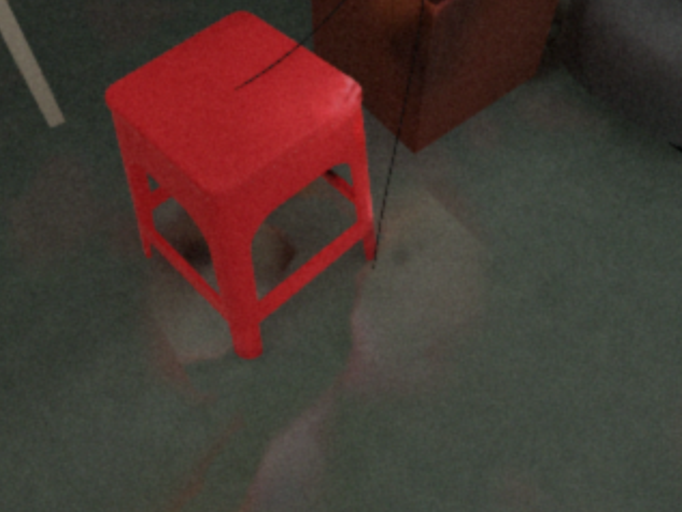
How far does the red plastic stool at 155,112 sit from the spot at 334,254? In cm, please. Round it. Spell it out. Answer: Forty-three centimetres.
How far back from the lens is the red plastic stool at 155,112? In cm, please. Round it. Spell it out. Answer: Ninety-four centimetres.
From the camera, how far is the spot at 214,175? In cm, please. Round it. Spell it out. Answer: Eighty-seven centimetres.
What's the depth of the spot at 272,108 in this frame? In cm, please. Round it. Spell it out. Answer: Ninety-four centimetres.
